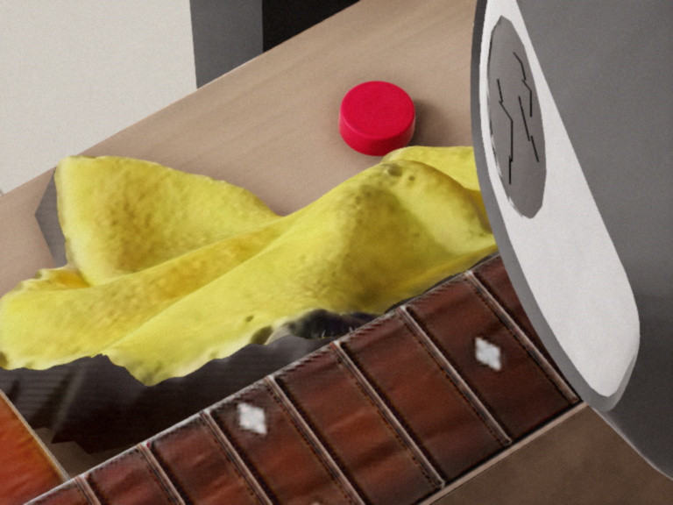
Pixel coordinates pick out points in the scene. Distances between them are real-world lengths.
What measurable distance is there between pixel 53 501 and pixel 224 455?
43 millimetres

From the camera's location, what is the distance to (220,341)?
0.404 metres

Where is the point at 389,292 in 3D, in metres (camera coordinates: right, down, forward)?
(0.016, 0.012, 0.430)

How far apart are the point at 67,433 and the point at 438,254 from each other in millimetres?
128

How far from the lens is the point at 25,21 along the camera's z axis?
1779mm

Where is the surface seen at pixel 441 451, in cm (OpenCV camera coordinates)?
(2.7, 5.1, 36.8)

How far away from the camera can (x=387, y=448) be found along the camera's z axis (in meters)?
0.367

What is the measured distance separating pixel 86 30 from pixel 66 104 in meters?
0.119

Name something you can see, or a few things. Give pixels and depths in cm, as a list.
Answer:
- red bottle cap (368, 131): 54.9 cm

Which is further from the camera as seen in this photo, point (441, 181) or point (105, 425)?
point (441, 181)

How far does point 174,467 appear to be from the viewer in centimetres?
35.9

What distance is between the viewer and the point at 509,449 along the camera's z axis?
0.374 m

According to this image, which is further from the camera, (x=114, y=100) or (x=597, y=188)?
(x=114, y=100)

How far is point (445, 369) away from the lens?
381mm

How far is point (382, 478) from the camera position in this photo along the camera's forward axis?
36.3 centimetres

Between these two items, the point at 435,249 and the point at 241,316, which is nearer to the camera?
the point at 241,316

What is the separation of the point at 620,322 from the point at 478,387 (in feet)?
0.581

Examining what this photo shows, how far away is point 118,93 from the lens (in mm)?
1720
